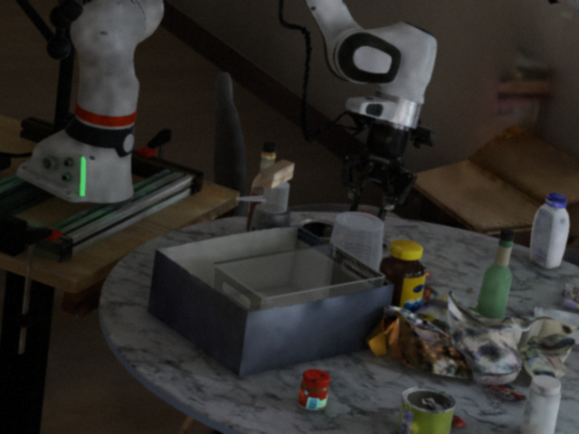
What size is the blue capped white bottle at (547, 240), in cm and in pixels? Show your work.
Real size ≈ 11.6 cm
Edges: (543, 266), (554, 208)
Size in pixels = √((554 − 543)² + (266 − 208)²) = 59 px
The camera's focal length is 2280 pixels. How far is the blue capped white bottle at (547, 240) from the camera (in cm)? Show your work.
Distance = focal length × real size ÷ size in pixels = 2280 × 11.6 ÷ 59 = 448.3 cm
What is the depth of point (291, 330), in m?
3.71
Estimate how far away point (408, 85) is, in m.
4.05
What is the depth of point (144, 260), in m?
4.07
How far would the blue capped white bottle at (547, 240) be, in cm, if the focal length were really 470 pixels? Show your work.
Distance = focal length × real size ÷ size in pixels = 470 × 11.6 ÷ 59 = 92.4 cm
